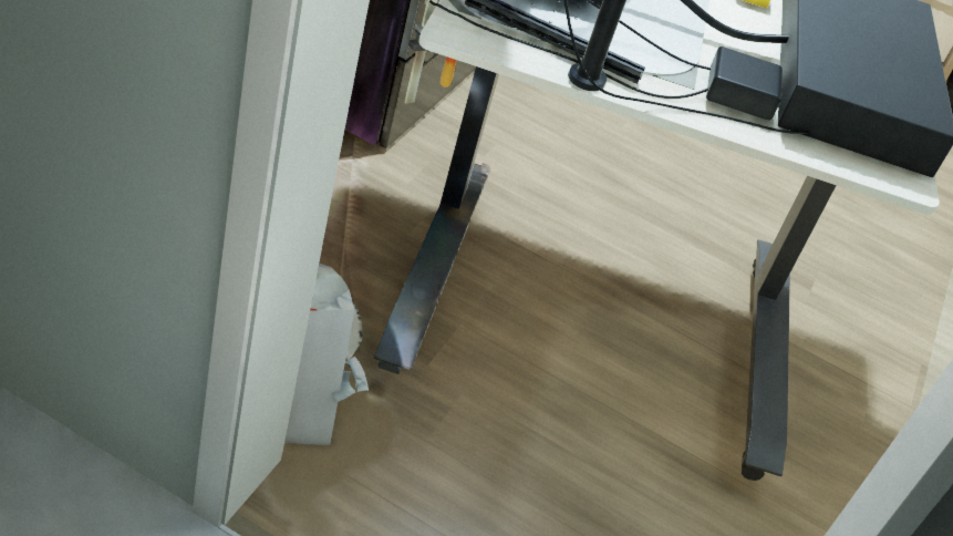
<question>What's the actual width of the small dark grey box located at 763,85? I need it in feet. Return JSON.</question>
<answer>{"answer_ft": 0.4}</answer>
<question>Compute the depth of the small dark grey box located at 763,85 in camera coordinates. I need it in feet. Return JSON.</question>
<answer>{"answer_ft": 6.1}</answer>
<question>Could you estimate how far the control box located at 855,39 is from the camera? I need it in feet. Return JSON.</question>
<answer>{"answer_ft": 6.6}</answer>
